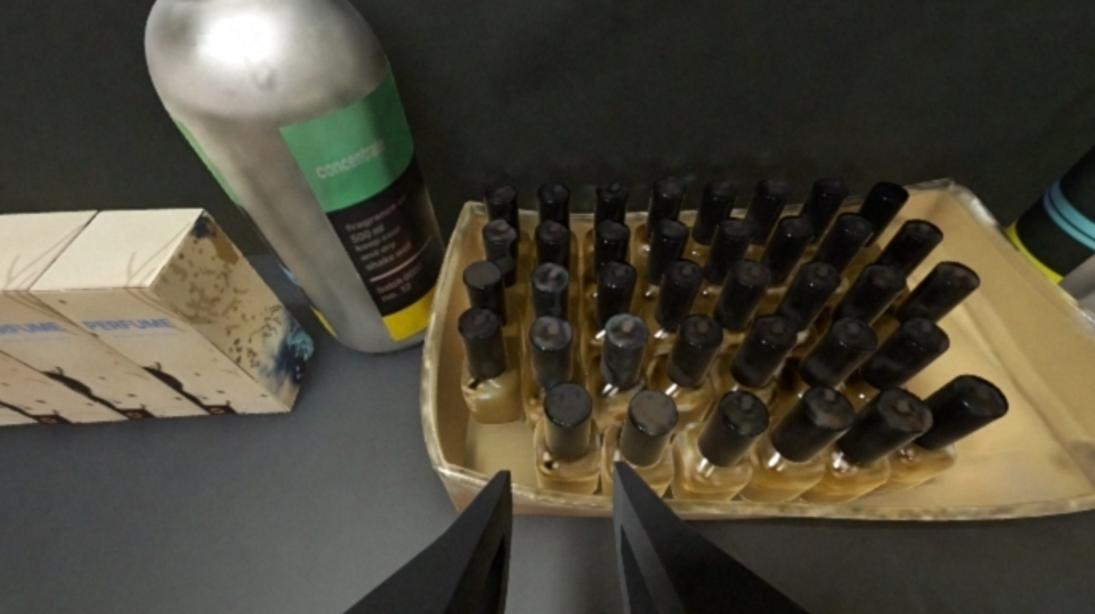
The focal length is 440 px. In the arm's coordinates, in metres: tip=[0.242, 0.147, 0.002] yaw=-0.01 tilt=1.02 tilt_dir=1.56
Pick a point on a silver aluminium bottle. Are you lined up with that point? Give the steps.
Silver aluminium bottle: at (318, 144)
Spot straight below the gripper: (563, 545)
Error right in the image ≈ -0.075 m
Error up in the image ≈ 0.094 m
Image right, in the arm's axes = (cos(yaw), sin(yaw)) = (cos(-0.01), sin(-0.01)) = (1.000, -0.010)
Image up, in the arm's axes = (-sin(yaw), cos(yaw)) = (0.010, 1.000)
Move = error right * image right + error up * image up = -0.075 * (1.000, -0.010) + 0.094 * (0.010, 1.000) = (-0.074, 0.095) m
New position = tip + move = (0.242, 0.147) + (-0.074, 0.095) = (0.168, 0.242) m
Distance to move = sqrt((-0.074)^2 + 0.095^2) = 0.120 m
Lined up (within 0.02 m)? 0.120 >= 0.02, so no
